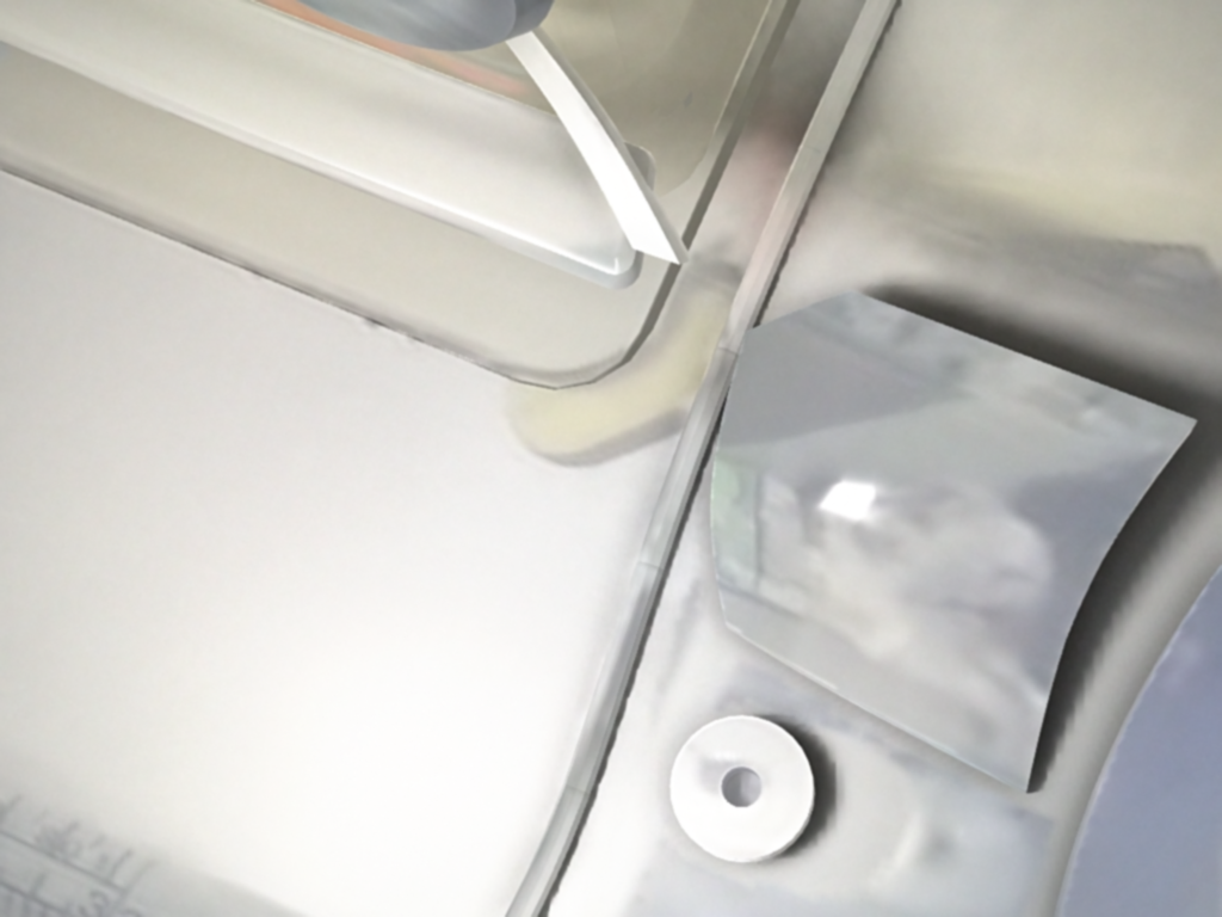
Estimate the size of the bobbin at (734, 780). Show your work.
True span ≈ 2.1 cm
Edges: (691, 736), (794, 840)
Span in the image = √((794 - 691)² + (840 - 736)²) = 146 px
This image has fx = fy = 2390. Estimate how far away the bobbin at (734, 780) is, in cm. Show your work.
Depth = focal length · true span / span in the image = 2390 · 2.1 / 146 = 34.4 cm
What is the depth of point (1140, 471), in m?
0.34
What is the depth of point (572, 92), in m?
0.30
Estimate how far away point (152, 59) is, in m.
0.32
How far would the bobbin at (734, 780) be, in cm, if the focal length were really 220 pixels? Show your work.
Depth = focal length · true span / span in the image = 220 · 2.1 / 146 = 3.2 cm
